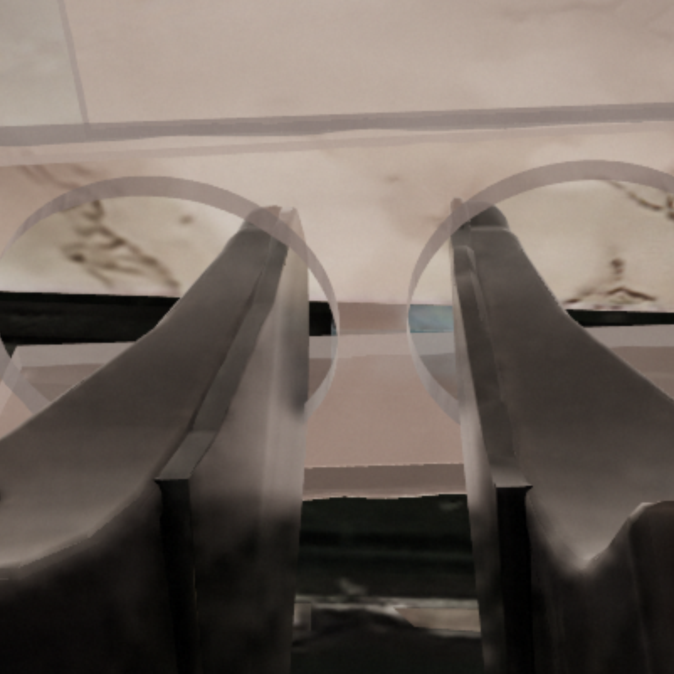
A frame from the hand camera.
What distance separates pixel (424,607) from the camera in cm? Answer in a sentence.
Along the camera's viewing axis, pixel (424,607) is 29.8 cm out.
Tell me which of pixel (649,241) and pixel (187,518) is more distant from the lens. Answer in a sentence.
Of pixel (649,241) and pixel (187,518), the more distant from the viewpoint is pixel (649,241).
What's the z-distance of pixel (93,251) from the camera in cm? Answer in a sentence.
Pixel (93,251) has a depth from the camera of 24.5 cm.
